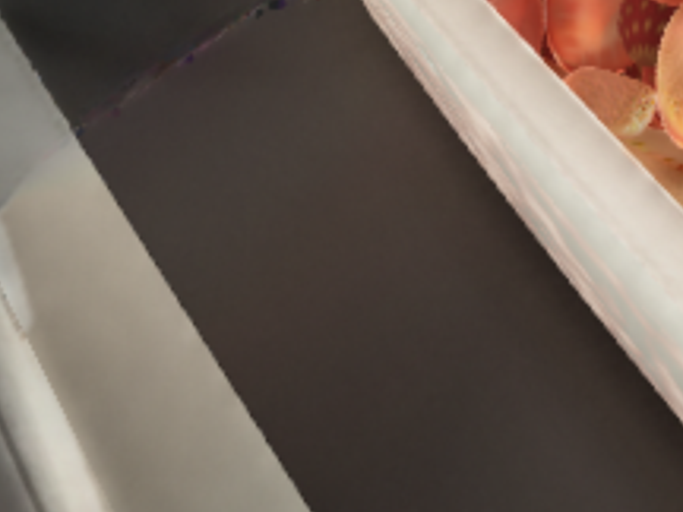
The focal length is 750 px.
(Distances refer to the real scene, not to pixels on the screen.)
> Say how far the spot at [11, 175] is from the spot at [681, 251].
0.255 metres
> Ranking the spot at [11, 175] and the spot at [681, 251] by distance from the camera, which comes out farther?
the spot at [11, 175]
> Distance from the spot at [577, 156] to the spot at [36, 80]?
0.257 metres
> distance camera the spot at [188, 444]
0.211 metres
> Range to the spot at [412, 393]?
0.190 metres
> Guess how far the spot at [577, 156] is from the lens.
0.081 metres
